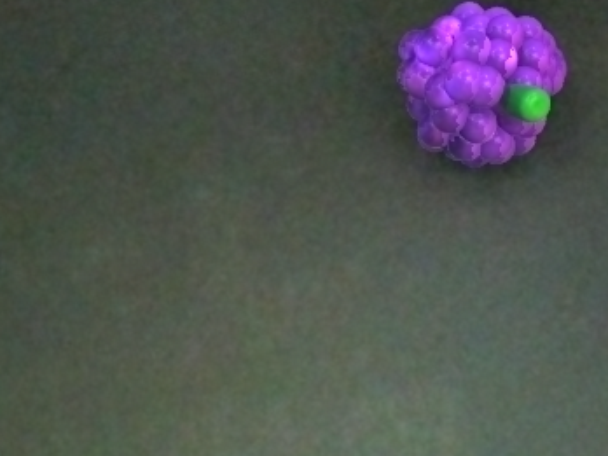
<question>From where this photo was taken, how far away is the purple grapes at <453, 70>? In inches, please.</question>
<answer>Looks like 6.3 in.</answer>
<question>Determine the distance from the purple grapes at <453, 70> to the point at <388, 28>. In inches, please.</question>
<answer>4.1 in</answer>
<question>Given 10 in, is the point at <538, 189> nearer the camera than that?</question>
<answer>Yep.</answer>
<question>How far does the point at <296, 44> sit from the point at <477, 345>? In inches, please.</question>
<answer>Close to 6.3 in.</answer>
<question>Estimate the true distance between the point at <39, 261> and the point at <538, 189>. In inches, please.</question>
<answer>It comes to 6.6 in.</answer>
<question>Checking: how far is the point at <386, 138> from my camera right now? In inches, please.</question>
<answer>It's roughly 8.4 in from the lens.</answer>
